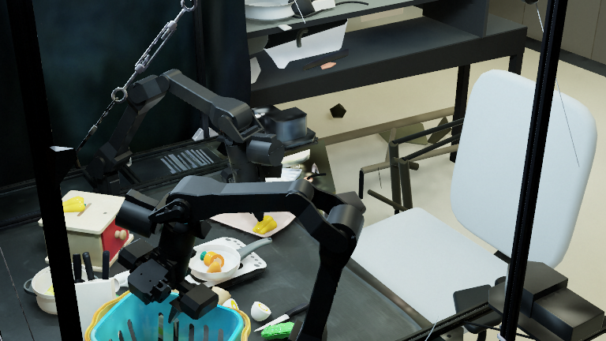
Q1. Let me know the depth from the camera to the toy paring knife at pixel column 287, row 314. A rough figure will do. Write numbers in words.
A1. One hundred sixty-three centimetres.

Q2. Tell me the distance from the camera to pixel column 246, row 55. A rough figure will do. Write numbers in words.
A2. Two hundred forty-five centimetres.

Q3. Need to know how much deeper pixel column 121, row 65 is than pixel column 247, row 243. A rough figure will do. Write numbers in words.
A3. Twenty-nine centimetres.

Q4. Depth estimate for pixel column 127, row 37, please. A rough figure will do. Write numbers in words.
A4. Two hundred fifteen centimetres.

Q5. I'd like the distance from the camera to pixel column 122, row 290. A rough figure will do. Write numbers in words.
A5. One hundred seventy-two centimetres.

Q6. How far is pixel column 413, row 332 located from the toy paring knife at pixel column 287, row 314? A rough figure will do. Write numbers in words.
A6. Twenty-five centimetres.

